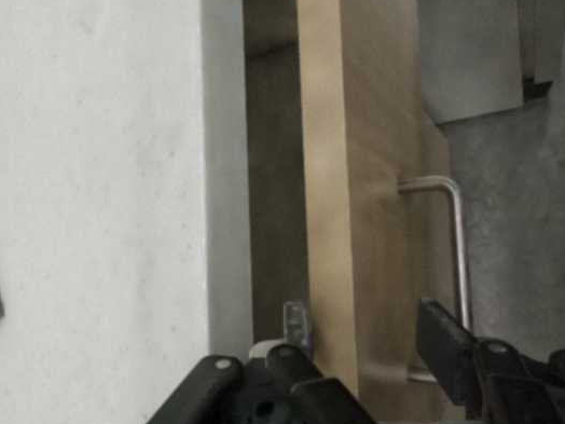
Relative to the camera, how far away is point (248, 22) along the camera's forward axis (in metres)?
0.292

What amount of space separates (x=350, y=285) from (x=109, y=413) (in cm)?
11.8

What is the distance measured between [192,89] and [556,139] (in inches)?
35.38

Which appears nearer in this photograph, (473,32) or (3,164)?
(3,164)

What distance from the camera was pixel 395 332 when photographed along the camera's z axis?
0.638 ft

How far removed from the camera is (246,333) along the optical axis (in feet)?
0.527

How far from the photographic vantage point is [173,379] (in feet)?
0.486

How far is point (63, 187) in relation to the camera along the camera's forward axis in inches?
7.66

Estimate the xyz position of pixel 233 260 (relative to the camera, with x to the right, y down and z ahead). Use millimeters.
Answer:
(-20, 19, 157)

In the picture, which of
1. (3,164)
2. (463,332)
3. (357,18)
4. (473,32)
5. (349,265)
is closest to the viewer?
(463,332)

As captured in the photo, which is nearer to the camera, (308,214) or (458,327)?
(458,327)

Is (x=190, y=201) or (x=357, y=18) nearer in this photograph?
(x=190, y=201)

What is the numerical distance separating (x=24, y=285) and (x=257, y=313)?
0.170 m

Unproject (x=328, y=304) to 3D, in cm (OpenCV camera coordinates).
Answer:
(1.8, 3.7, 15.7)

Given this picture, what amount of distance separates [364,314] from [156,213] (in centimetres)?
9.3

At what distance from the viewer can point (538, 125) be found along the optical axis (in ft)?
2.778

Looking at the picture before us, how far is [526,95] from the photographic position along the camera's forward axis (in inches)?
32.27

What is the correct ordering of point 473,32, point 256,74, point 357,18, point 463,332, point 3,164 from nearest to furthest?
point 463,332, point 357,18, point 3,164, point 256,74, point 473,32

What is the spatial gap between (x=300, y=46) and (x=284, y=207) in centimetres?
15.9

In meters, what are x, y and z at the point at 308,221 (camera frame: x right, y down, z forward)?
(0.011, 0.004, 0.164)

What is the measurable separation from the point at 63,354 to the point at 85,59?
5.61 inches

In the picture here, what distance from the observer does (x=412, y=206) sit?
244 mm

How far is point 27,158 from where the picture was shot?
214 mm
